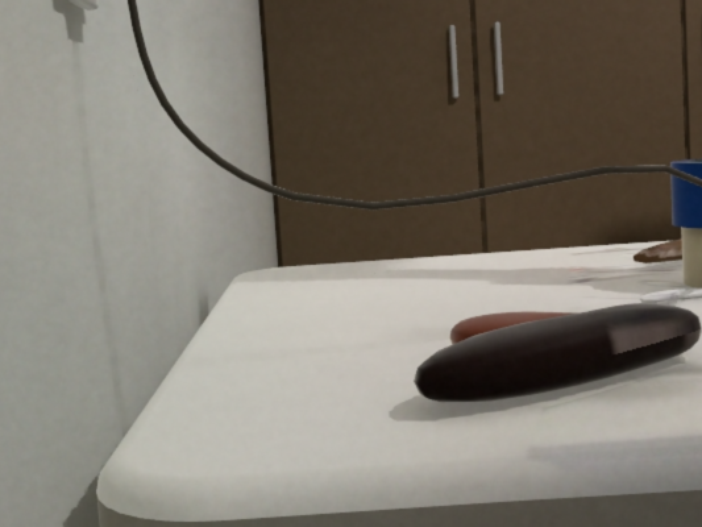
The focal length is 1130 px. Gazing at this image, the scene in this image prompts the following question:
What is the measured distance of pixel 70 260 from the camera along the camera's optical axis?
0.608m

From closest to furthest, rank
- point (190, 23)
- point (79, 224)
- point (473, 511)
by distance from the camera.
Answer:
point (473, 511), point (79, 224), point (190, 23)

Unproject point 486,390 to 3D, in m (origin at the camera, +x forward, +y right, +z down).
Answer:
(0.531, 0.064, 0.060)

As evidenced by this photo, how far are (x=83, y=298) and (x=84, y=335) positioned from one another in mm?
21

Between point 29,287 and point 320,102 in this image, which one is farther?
point 320,102

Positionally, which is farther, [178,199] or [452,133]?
[452,133]

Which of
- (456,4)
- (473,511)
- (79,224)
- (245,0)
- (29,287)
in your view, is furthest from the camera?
(456,4)

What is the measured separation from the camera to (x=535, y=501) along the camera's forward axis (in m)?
0.451

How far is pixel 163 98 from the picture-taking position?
64.9cm

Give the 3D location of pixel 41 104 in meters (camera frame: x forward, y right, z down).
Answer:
(0.569, -0.156, -0.080)

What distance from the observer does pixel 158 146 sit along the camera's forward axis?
0.942 meters

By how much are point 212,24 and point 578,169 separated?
51.30 inches

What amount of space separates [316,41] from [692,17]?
84.0 cm

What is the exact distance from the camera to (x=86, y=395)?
2.045 feet

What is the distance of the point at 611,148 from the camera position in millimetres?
2557

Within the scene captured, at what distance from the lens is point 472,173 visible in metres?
2.558

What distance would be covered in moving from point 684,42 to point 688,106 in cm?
14.2

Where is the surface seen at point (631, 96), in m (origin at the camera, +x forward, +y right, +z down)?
(2.544, 0.631, -0.375)

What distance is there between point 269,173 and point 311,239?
0.603 ft

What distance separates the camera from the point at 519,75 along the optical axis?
2.535 m

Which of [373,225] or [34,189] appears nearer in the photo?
[34,189]

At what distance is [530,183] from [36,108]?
0.999ft

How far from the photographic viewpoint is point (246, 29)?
2095mm
